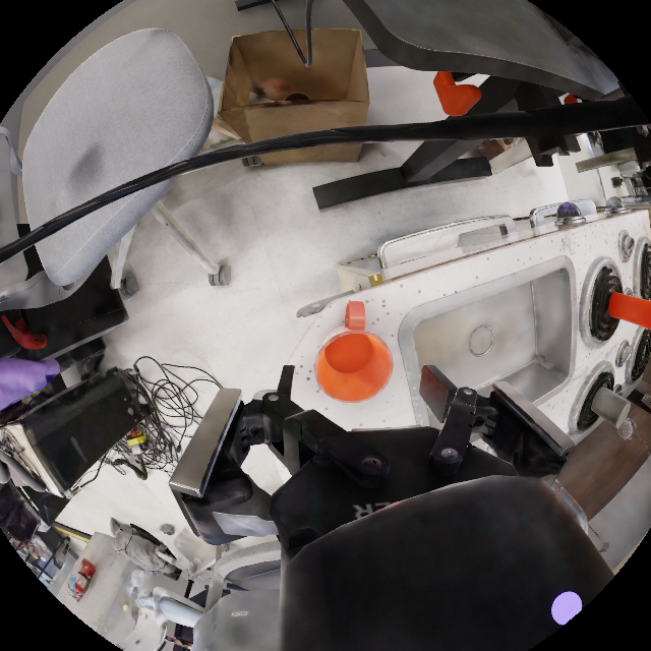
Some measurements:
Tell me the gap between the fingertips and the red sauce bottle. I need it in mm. 365 mm
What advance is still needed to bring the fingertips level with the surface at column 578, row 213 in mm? 95 mm
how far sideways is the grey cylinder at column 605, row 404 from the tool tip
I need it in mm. 394 mm to the right
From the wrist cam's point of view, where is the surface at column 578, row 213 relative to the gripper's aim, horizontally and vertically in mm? 344 mm to the right and 166 mm up
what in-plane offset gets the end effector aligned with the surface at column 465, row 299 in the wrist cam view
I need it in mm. 109 mm to the right and 37 mm up
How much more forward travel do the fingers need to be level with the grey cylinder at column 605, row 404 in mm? 7 mm
